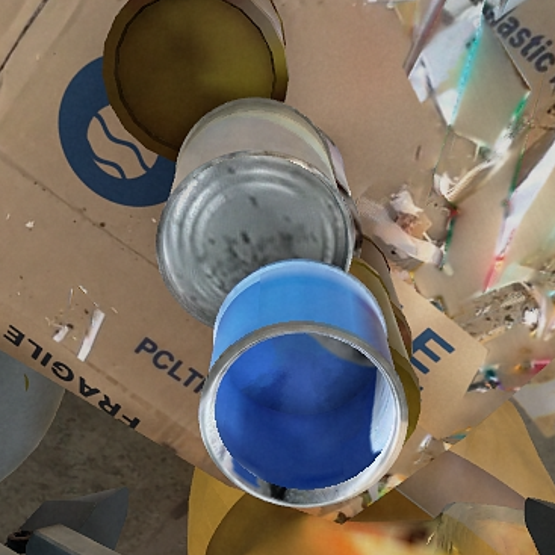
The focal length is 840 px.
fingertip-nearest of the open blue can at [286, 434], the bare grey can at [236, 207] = the open blue can
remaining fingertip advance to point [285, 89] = 6.8 inches
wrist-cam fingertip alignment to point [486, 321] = right by 4.7 inches, then up by 0.4 inches
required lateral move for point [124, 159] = left
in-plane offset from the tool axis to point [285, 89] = left by 0.5 inches, then up by 5.3 inches
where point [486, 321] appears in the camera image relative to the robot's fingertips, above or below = above
